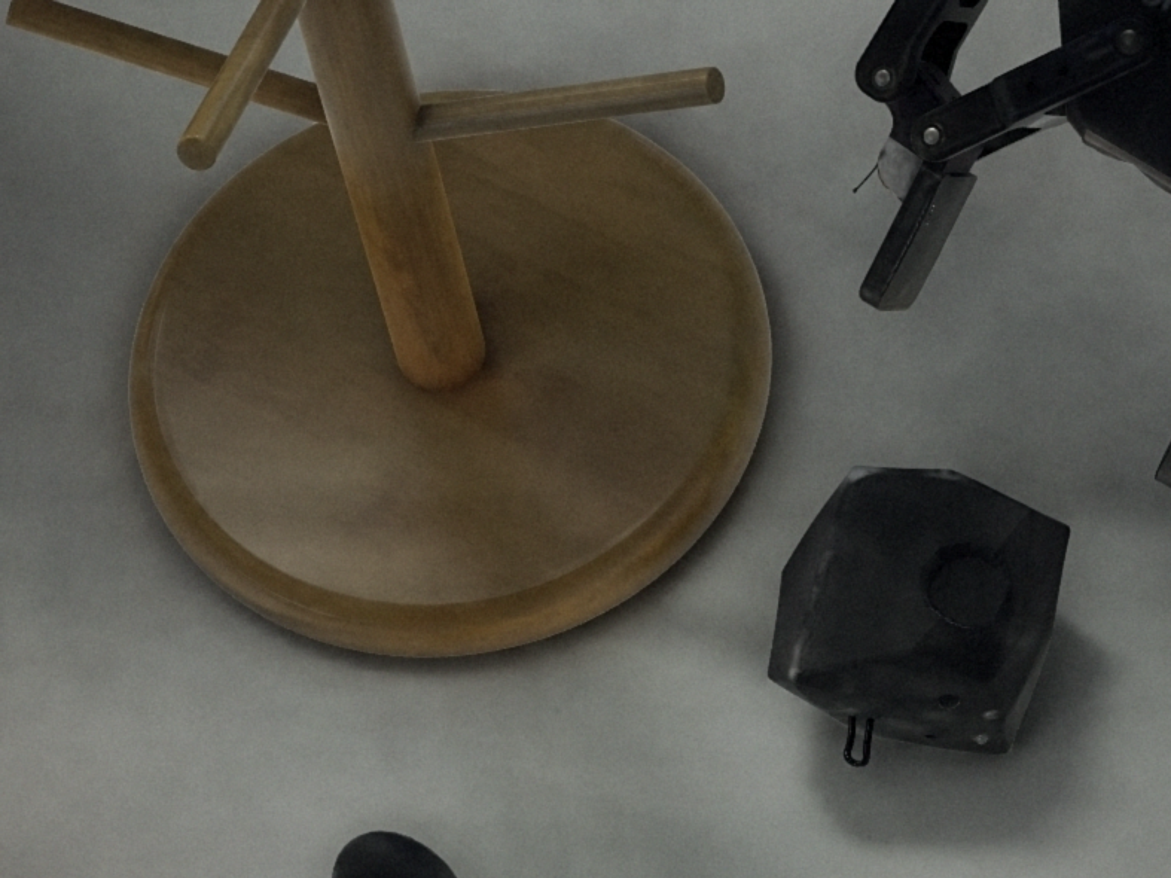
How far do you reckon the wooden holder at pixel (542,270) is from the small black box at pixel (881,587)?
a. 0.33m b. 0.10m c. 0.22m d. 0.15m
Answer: d
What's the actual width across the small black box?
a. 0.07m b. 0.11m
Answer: a
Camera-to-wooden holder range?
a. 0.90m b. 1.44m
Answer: b
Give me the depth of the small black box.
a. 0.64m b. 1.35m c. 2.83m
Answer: b
